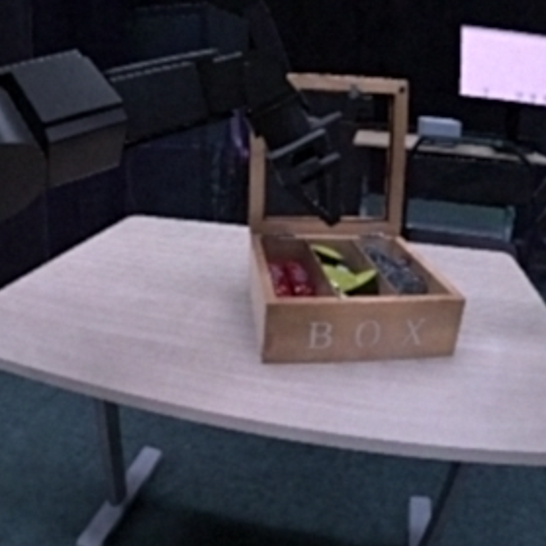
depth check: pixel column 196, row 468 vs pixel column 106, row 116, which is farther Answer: pixel column 196, row 468
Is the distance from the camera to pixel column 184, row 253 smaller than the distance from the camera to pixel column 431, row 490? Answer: yes
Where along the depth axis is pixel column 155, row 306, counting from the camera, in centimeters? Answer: 66.0 cm
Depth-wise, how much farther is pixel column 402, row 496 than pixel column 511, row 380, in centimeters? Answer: 62.3 cm
